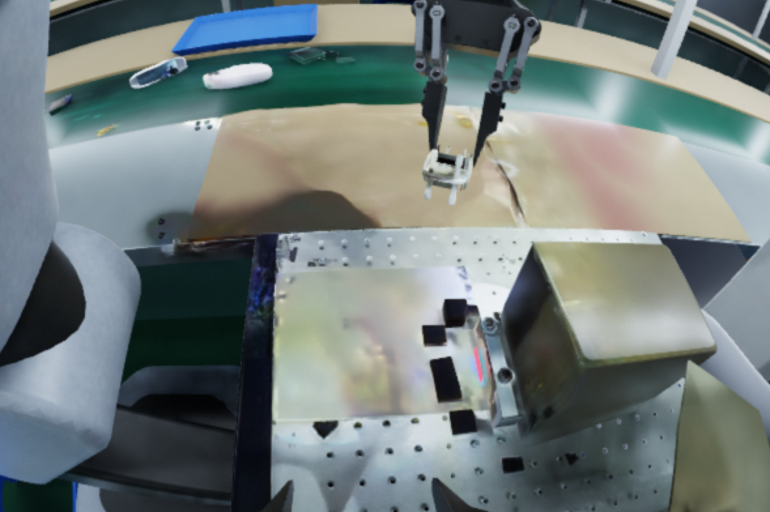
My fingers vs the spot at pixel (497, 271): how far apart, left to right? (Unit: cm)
Right: 15.6 cm.
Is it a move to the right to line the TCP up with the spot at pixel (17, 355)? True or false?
False.
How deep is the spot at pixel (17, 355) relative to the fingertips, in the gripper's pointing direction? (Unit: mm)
78 mm.
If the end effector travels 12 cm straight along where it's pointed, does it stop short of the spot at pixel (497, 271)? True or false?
True.
